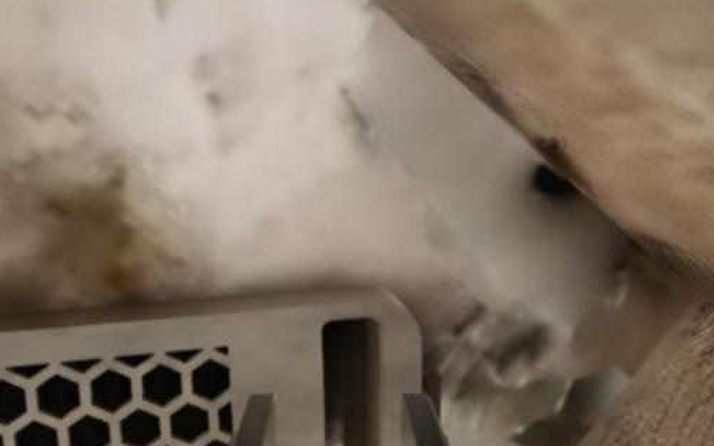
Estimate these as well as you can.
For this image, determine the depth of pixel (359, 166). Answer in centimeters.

19.4 cm or so.

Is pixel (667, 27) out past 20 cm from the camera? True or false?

false

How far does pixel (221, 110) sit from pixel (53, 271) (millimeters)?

About 73 mm apart.

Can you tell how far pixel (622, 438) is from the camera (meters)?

I'd say 0.231 m.

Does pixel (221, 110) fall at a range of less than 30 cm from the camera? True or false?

true

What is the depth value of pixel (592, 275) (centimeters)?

Looks like 22.6 cm.

